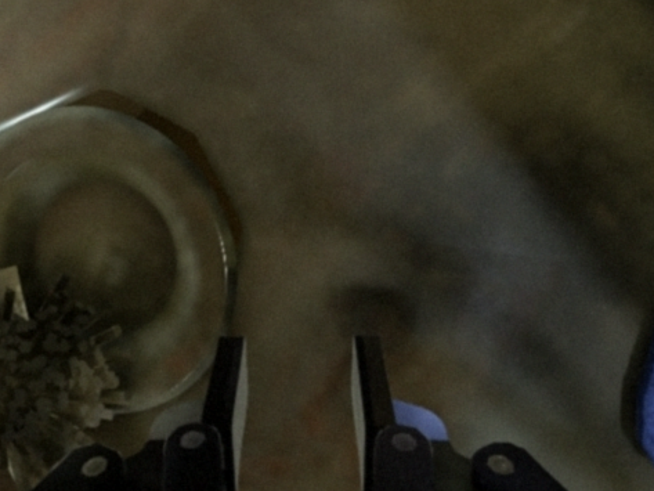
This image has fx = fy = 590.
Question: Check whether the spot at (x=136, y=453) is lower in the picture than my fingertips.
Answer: yes

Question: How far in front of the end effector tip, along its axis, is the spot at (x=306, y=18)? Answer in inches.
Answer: roughly 1.7 inches

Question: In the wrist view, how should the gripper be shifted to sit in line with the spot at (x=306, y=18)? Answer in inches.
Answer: 0.1 inches right and 3.7 inches up

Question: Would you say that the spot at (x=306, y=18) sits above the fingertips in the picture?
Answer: yes

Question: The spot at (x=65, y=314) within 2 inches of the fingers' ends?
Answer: no

